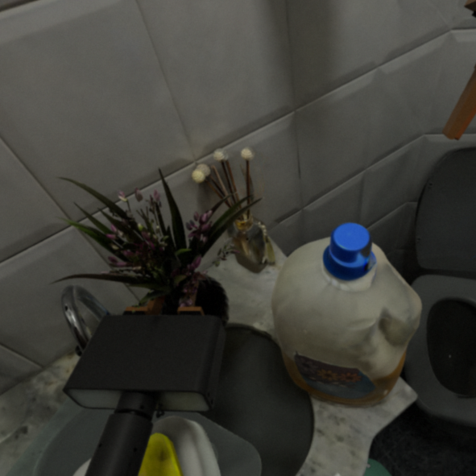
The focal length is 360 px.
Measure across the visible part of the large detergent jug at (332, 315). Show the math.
Physical size ≈ 19.1 cm
Edge pixels: (272, 292), (408, 344)
Size in pixels = sqrt((408 - 272)^2 + (344 - 292)^2) = 146 px
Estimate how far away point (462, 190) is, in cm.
106.3
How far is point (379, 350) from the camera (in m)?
0.455
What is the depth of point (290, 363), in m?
0.524
